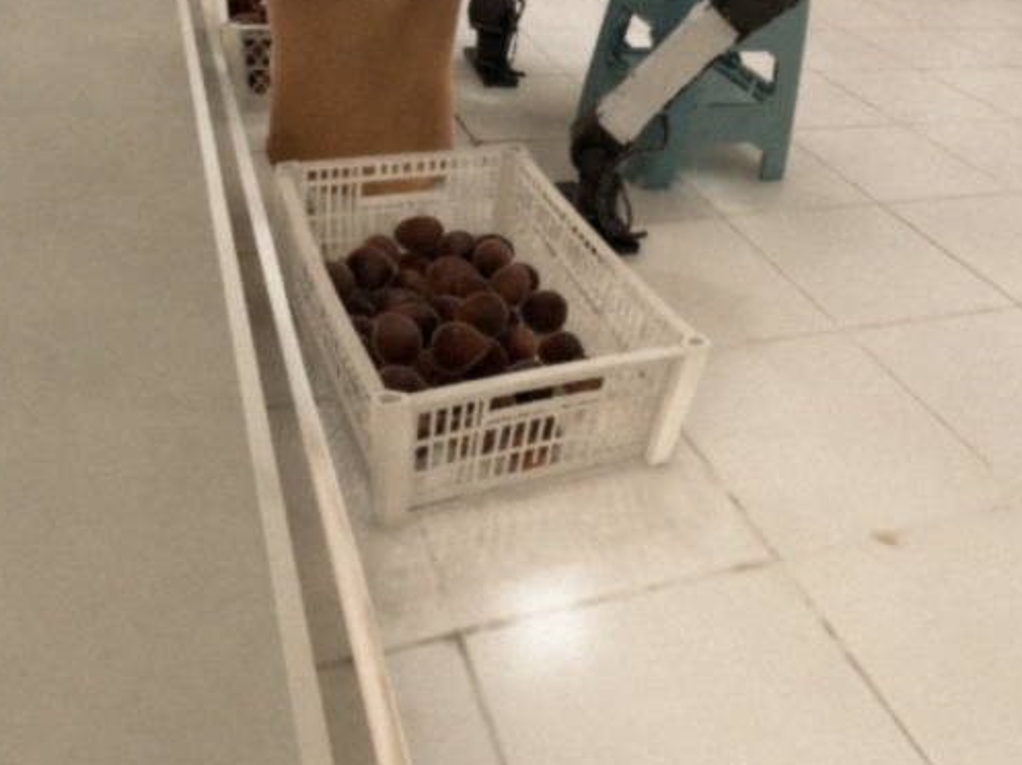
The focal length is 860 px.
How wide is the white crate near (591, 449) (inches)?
About 14.1 inches
